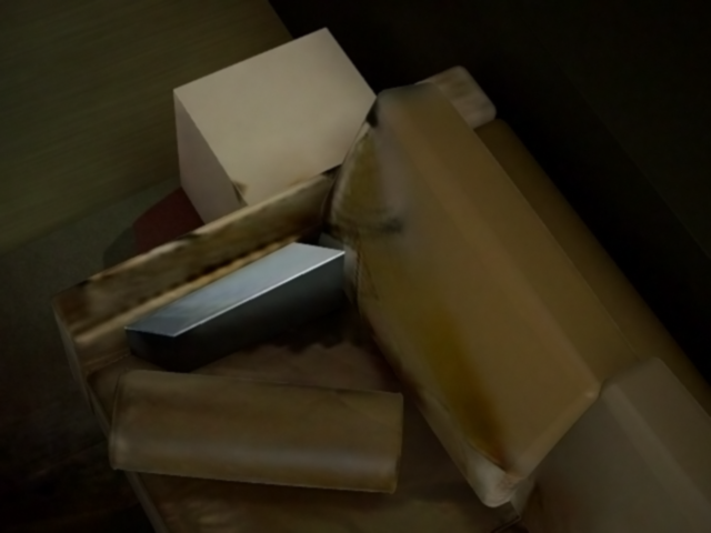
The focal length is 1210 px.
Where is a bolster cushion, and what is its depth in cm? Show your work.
Position in the image: (166, 422)
Edges: (110, 418), (402, 444)
Apparent size = √((402 − 110)² + (444 − 418)²) = 293 px
Real size ≈ 48.1 cm
Depth = focal length × real size ÷ apparent size = 1210 × 48.1 ÷ 293 = 198.6 cm
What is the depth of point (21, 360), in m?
2.658
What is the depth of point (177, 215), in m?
2.870
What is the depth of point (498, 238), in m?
1.926
